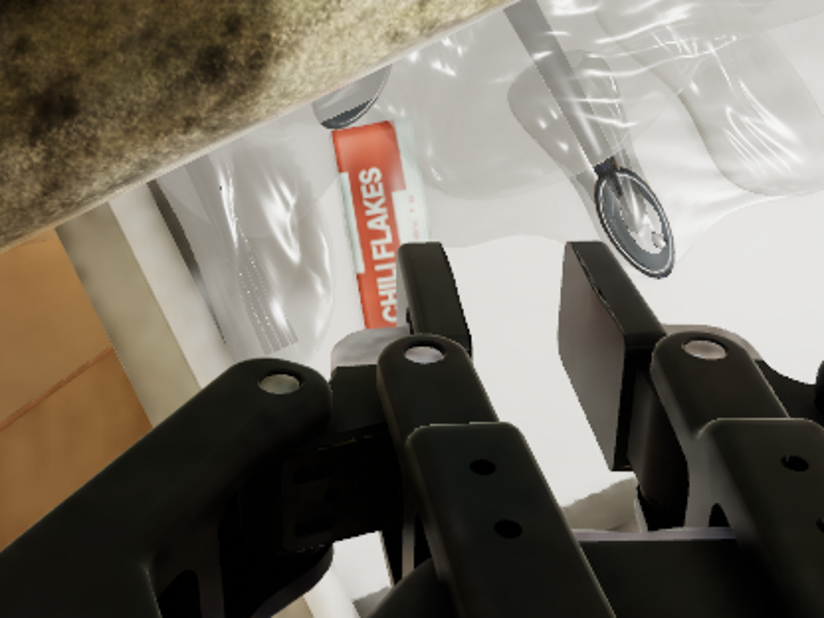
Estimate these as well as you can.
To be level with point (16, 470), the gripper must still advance 23 centimeters.
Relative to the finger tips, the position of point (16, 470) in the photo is lower.
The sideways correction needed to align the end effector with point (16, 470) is 17 centimeters left.
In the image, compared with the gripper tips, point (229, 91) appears higher.
